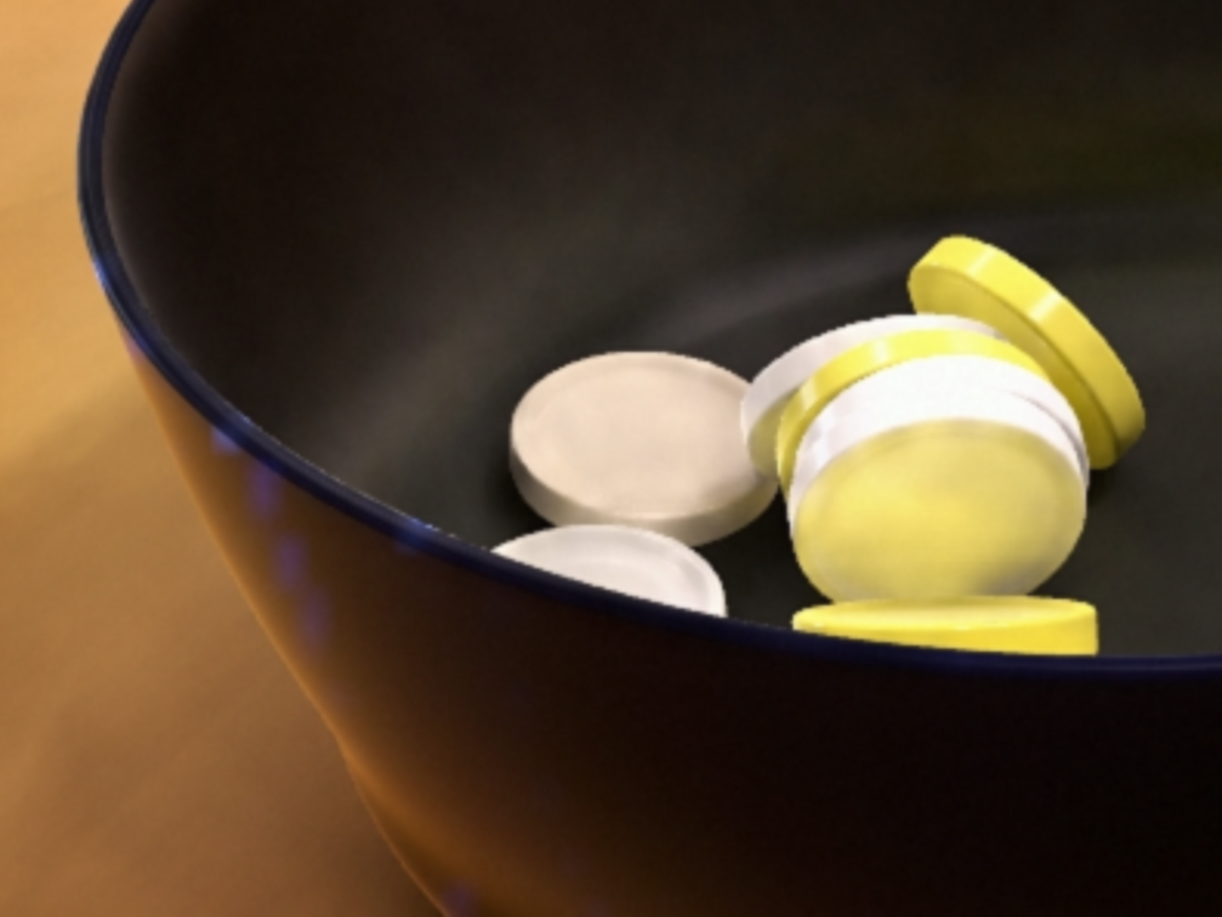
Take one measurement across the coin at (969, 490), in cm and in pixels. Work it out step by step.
Actual span ≈ 2.6 cm
Edges: (790, 498), (1082, 486)
Apparent span = √((1082 - 790)² + (498 - 486)²) = 292 px
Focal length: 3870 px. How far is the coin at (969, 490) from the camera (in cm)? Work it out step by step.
Distance = focal length · actual span / apparent span = 3870 · 2.6 / 292 = 34.5 cm
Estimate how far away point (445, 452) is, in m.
0.374
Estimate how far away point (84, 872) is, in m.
0.342
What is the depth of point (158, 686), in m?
0.364
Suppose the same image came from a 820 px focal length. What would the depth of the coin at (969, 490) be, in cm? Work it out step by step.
Distance = focal length · actual span / apparent span = 820 · 2.6 / 292 = 7.3 cm
